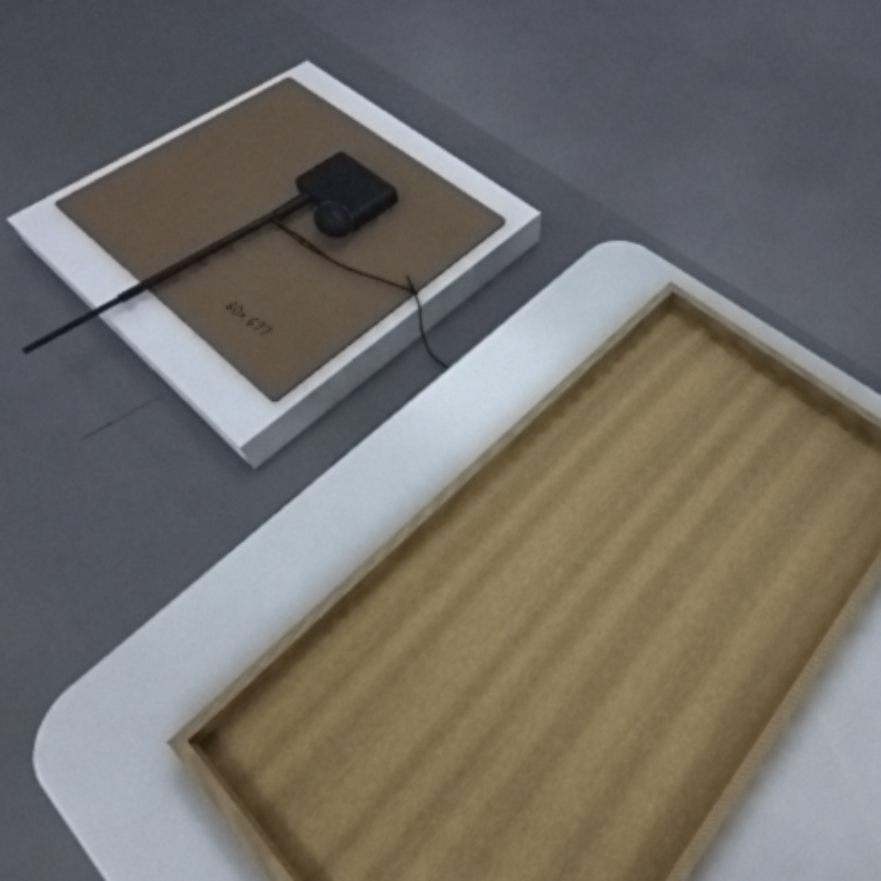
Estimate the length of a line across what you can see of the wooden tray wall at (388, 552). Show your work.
Physical size ≈ 48.1 cm
Edges: (176, 748), (676, 287)
Size in the image = √((676 − 176)² + (748 − 287)²) = 680 px
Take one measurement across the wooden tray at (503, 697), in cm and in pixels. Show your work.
Physical size ≈ 24.3 cm
Edges: (448, 510), (714, 793)
Size in the image = √((714 − 448)² + (793 − 510)²) = 388 px
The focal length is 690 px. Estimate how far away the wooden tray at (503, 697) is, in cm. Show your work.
Distance = focal length × physical size / size in the image = 690 × 24.3 / 388 = 43.2 cm
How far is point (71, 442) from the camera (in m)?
1.387
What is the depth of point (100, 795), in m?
0.401
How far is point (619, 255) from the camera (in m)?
0.651
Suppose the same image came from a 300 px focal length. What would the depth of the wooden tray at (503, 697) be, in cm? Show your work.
Distance = focal length × physical size / size in the image = 300 × 24.3 / 388 = 18.8 cm
